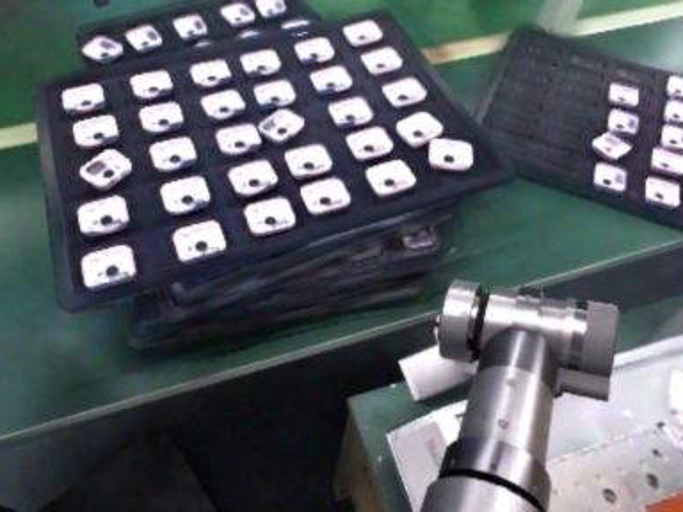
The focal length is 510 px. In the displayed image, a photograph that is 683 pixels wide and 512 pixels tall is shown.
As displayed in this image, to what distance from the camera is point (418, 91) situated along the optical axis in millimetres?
589

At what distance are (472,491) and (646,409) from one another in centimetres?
34.8

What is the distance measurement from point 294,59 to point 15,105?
417mm

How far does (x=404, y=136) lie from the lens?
540 millimetres

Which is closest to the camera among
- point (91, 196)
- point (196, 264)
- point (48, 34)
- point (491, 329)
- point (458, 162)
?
point (491, 329)

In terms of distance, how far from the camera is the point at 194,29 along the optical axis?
66.0cm

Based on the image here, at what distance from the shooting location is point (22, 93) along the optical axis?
72.0 cm

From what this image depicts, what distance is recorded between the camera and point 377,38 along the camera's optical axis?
637 mm

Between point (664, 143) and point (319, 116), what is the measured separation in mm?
460

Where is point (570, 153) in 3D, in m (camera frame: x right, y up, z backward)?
(0.297, 0.133, -0.691)

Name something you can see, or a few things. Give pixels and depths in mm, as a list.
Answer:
- stacked black tray (144,319): 462 mm
- white component (390,63): 620 mm

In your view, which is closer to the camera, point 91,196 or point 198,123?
point 91,196

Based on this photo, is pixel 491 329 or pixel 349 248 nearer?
pixel 491 329

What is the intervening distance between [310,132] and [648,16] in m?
0.69

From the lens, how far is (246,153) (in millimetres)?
528

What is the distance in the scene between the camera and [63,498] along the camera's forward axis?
101.9 centimetres

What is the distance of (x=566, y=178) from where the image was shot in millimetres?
664

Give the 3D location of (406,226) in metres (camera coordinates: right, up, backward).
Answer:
(0.064, 0.029, -0.516)
